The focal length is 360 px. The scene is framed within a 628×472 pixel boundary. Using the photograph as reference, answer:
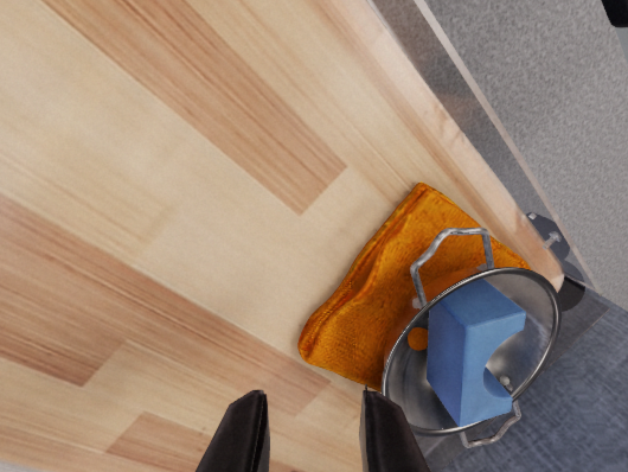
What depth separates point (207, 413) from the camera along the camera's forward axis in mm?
198

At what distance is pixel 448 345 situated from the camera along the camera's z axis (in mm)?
170

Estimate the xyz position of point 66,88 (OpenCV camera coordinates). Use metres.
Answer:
(-0.080, -0.050, 0.118)

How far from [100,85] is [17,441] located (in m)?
0.16

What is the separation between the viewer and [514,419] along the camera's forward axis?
20.9 centimetres

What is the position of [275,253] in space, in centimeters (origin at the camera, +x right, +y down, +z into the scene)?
(-1.6, 0.5, 16.6)

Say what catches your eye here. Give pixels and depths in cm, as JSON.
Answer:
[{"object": "blue block", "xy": [478, 333], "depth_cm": 15.4}]

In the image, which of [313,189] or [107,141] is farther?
[313,189]

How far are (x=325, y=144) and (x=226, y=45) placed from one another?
5.2 centimetres

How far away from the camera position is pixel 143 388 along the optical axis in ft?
0.59

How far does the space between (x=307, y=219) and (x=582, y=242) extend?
1.30 m

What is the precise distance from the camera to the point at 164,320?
0.546ft

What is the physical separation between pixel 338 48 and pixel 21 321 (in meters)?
0.16

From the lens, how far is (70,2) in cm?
10.7

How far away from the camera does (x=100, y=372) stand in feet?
0.56

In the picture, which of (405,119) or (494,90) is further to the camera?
(494,90)

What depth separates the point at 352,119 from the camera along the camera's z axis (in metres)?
0.15

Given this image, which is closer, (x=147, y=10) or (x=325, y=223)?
(x=147, y=10)
